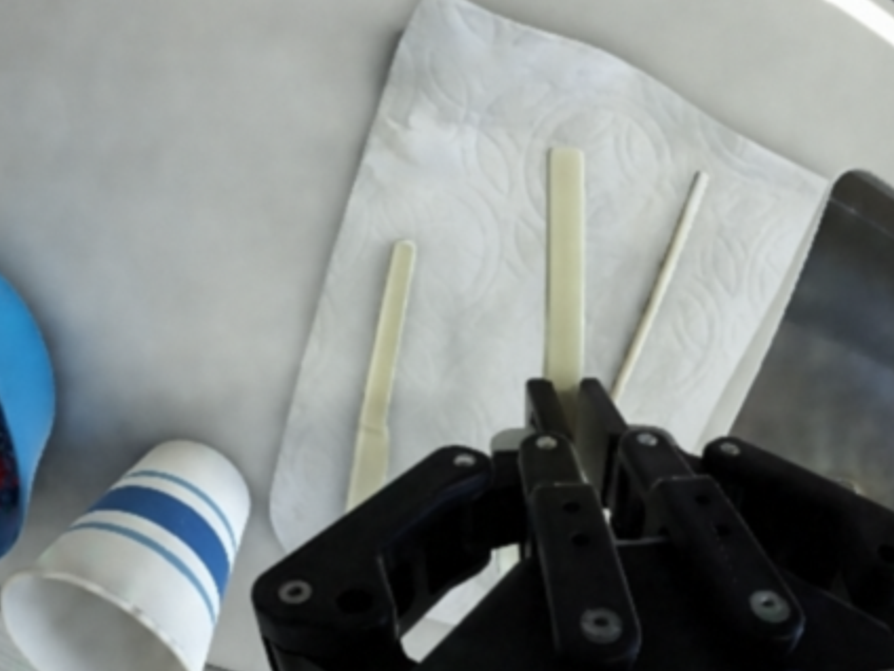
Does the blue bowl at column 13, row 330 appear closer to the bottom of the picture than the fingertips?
no
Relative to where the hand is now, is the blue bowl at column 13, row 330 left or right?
left
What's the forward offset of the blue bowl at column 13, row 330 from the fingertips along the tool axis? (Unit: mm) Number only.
52
